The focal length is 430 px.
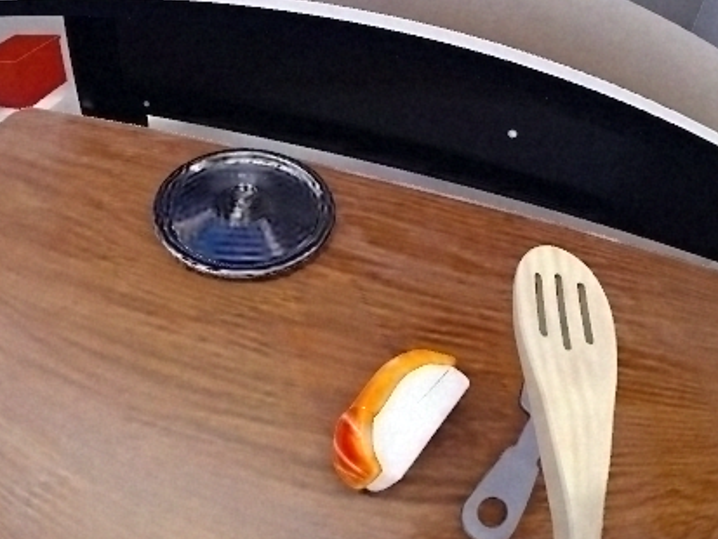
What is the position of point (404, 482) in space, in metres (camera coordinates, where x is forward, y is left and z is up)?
(0.147, -0.018, -0.080)

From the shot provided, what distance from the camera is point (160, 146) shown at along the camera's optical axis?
24.2cm

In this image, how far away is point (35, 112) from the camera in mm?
245

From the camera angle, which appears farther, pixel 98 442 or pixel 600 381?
pixel 98 442

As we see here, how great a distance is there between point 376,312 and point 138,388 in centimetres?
10.8

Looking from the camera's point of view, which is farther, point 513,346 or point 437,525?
point 513,346

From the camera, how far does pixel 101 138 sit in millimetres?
238

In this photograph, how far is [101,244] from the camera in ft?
0.614

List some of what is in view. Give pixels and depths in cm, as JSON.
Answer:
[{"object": "gray slotted spatula", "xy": [520, 459], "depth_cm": 15.5}, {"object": "wooden slotted spatula", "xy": [560, 376], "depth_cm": 9.1}, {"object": "pot lid", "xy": [212, 228], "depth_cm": 20.5}]

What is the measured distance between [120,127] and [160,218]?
105 mm

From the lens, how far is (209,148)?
9.77 inches

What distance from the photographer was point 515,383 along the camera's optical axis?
18.2 cm

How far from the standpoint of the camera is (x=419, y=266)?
21.7 centimetres

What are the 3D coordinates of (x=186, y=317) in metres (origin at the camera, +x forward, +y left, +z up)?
(0.174, 0.073, -0.022)

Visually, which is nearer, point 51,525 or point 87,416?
point 51,525

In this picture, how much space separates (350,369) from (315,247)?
6.3 centimetres

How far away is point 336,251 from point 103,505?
15.5cm

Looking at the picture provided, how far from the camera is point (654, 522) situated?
5.60 inches
